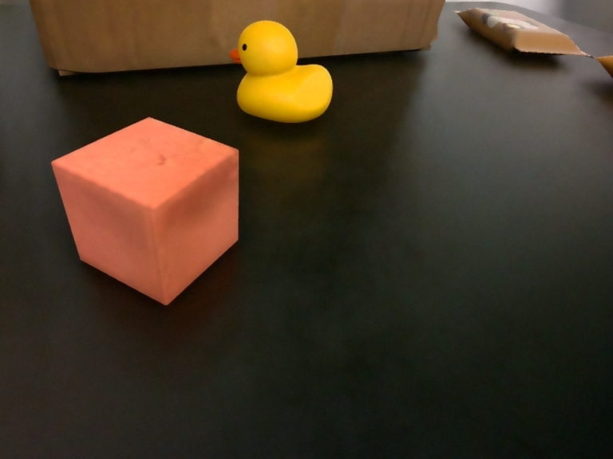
Given the yellow rubber duck seen at (265, 88) and the orange cube block seen at (151, 233), the farther one from the lens is the yellow rubber duck.
The range from the camera to the brown biscuit packet seen at (514, 39) is 36.5 centimetres.
Relative to the camera, the spot at pixel (383, 88) is deeper than the spot at pixel (127, 143) by 15.5 centimetres.
Looking through the camera, the spot at pixel (554, 198) is about 18.9 centimetres away.
The spot at pixel (346, 453) is at a depth of 9.4 centimetres.
The scene depth at the spot at pixel (599, 114) is 28.0 centimetres.
When the spot at pixel (599, 294) and the spot at pixel (538, 15) are compared by distance to the camera, the closer is the spot at pixel (599, 294).
